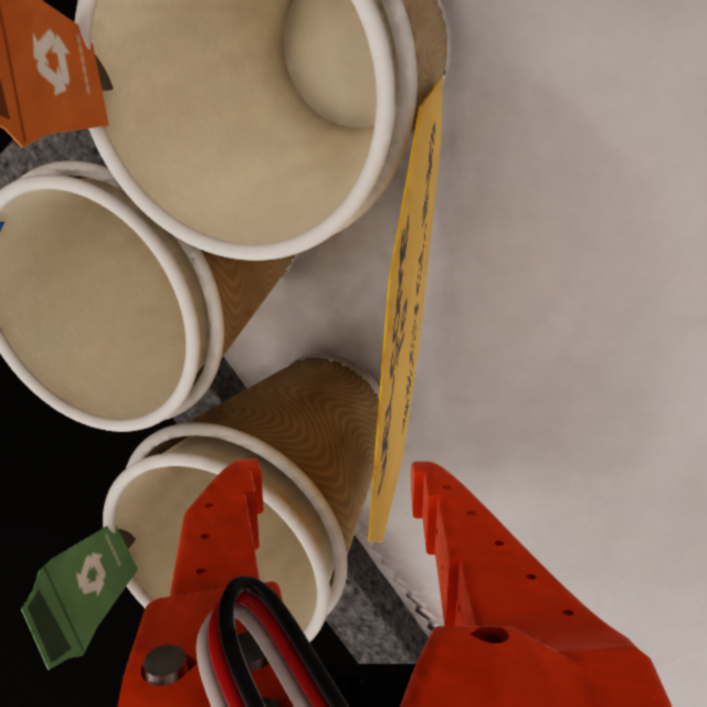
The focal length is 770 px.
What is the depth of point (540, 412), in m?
0.29
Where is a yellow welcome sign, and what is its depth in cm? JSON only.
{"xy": [408, 268], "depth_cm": 19.4}
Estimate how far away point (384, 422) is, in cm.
18.9
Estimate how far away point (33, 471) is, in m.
1.60
